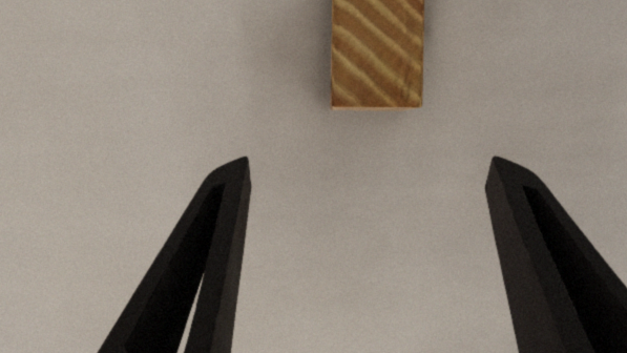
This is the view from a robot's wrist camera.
Which is closest to the camera between the wooden building block near (x=394, y=29) and the surface at (x=354, y=351)?
Answer:
The wooden building block near (x=394, y=29).
Need depth of the surface at (x=508, y=83) from the camera. (in centimetres)
Answer:
~18.3 cm.
How far from the camera would you say the surface at (x=15, y=87) is? (in centimetres)
Answer:
~19.0 cm.
In the actual world, the surface at (x=508, y=83) is how far from the wooden building block near (x=394, y=29)? (in centimetres)
Answer:
~4.9 cm.
